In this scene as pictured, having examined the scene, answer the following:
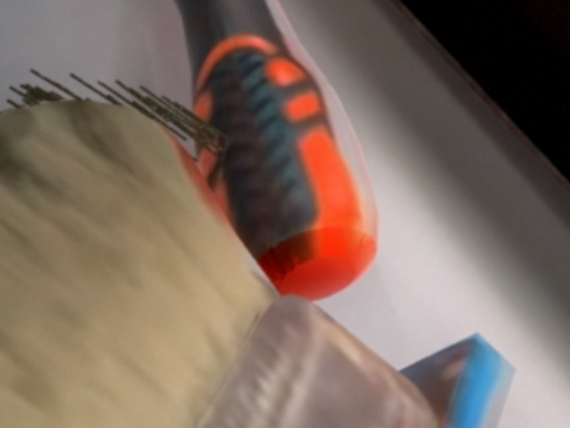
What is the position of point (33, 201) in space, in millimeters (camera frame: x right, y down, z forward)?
(-32, -2, 171)

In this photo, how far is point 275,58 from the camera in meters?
0.216

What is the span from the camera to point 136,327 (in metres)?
0.168

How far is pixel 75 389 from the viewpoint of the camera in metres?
0.157

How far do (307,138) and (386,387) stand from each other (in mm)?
41

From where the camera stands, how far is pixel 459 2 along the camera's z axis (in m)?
0.295

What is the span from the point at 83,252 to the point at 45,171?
0.013 metres

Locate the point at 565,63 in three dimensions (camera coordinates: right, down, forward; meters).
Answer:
(0.060, -0.032, 0.288)

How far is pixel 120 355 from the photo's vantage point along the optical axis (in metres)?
0.164

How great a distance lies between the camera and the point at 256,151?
8.07 inches

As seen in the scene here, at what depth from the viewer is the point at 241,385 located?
17.2cm

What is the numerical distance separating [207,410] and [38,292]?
0.025 m

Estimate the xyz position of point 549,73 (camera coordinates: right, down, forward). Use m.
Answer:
(0.057, -0.030, 0.291)

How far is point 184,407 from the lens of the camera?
16.6cm

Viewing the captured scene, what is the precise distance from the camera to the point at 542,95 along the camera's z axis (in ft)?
0.962
